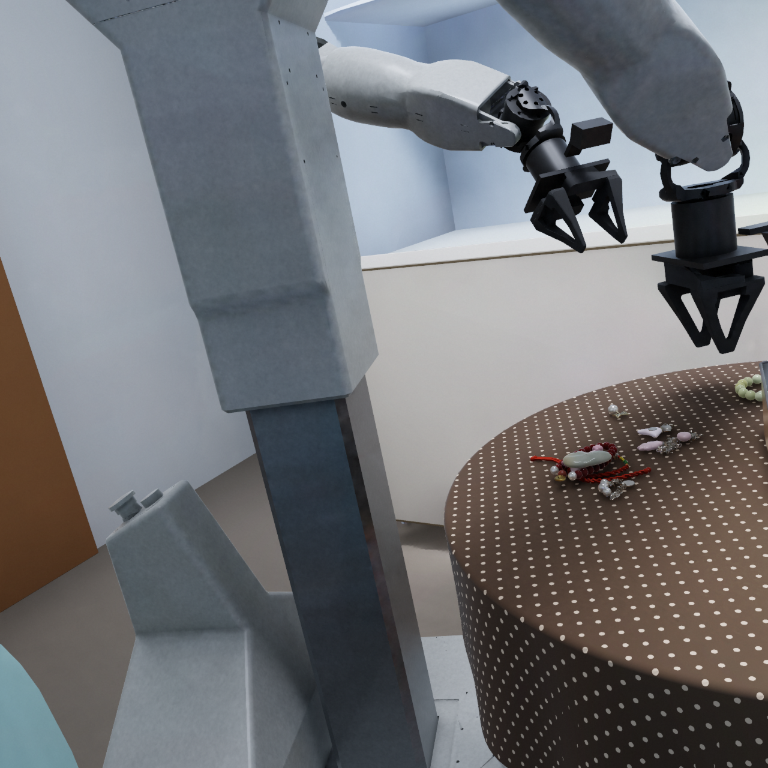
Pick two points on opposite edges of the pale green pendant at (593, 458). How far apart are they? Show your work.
True size: about 4.2 cm
Opposite edges: (562, 460), (610, 458)
Size in pixels = sqrt((610 - 562)^2 + (460 - 458)^2) = 48 px
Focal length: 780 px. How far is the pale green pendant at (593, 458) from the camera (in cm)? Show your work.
Depth = focal length * true size / size in pixels = 780 * 4.2 / 48 = 68.2 cm
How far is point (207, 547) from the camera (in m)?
1.02
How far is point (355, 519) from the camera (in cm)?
91.3
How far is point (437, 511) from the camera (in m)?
2.02
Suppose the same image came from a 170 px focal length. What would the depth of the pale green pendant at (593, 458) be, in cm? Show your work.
Depth = focal length * true size / size in pixels = 170 * 4.2 / 48 = 14.9 cm
